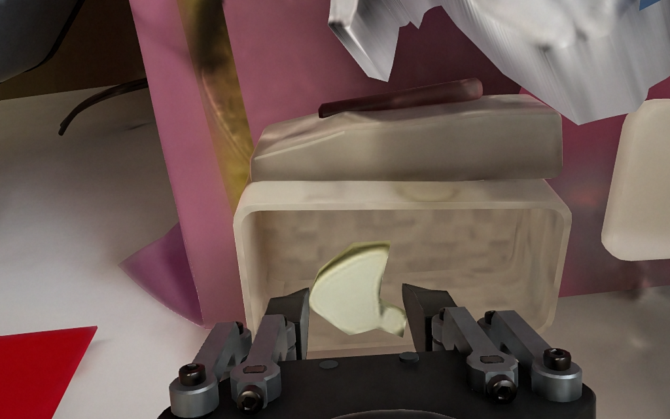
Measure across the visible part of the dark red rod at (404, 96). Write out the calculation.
True size: about 7.3 cm
Edge pixels: (319, 107), (482, 87)
Size in the image = sqrt((482 - 319)^2 + (107 - 87)^2) = 164 px
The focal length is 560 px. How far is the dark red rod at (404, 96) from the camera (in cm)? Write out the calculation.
Distance = focal length * true size / size in the image = 560 * 7.3 / 164 = 24.9 cm
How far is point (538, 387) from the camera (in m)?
0.117
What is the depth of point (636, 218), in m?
0.268
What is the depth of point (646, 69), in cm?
17.3
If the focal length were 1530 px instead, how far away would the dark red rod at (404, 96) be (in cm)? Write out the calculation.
Distance = focal length * true size / size in the image = 1530 * 7.3 / 164 = 68.1 cm
